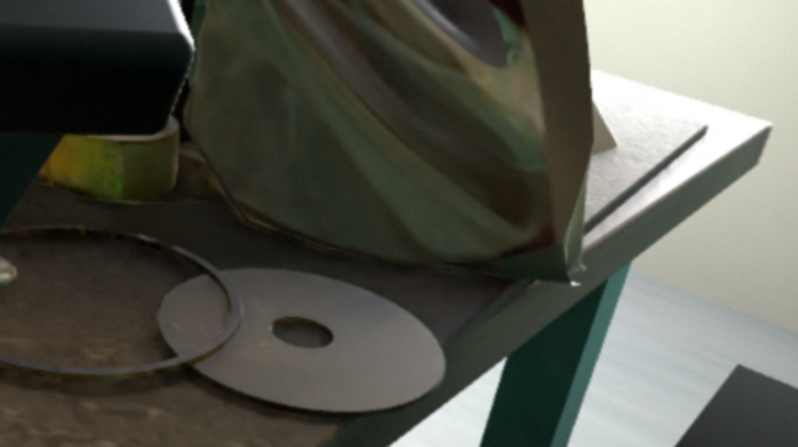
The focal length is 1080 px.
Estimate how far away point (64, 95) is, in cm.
17.5
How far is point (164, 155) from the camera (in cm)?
39.7
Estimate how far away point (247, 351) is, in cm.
30.5
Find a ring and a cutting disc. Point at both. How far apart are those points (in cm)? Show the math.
Ring: at (231, 296), depth ≈ 32.8 cm
Cutting disc: at (393, 344), depth ≈ 32.3 cm
Offset across the image ≈ 5.1 cm
Depth offset = 32.8 − 32.3 = 0.5 cm
Straight-line distance = √(offset across the image² + depth offset²) = √(5.1² + 0.5²) = 5.1 cm
